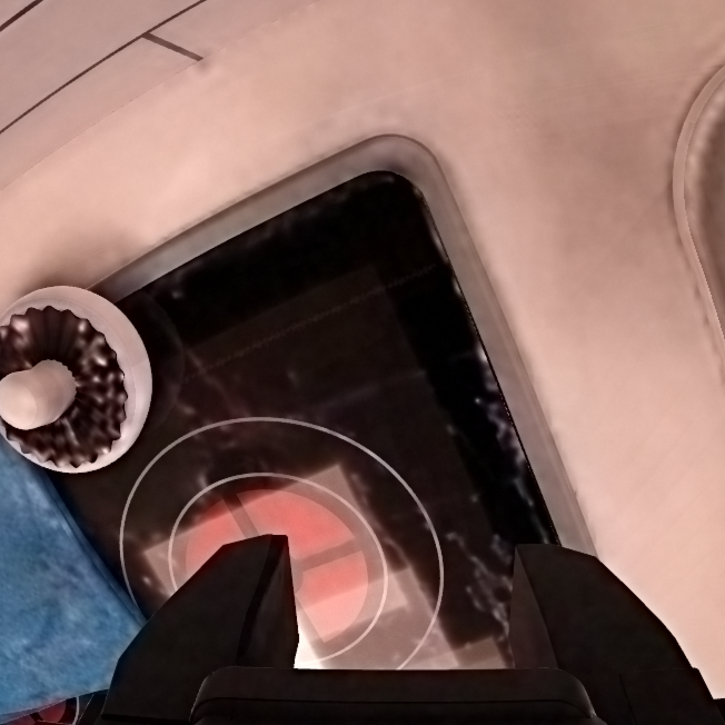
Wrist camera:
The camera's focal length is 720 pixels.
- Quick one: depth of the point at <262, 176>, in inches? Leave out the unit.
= 6.6
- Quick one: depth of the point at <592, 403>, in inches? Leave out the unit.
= 6.8
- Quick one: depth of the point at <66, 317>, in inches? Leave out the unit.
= 6.2
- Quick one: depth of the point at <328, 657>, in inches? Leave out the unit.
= 7.7
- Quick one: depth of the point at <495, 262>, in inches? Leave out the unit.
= 6.6
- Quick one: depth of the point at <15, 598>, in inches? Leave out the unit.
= 7.5
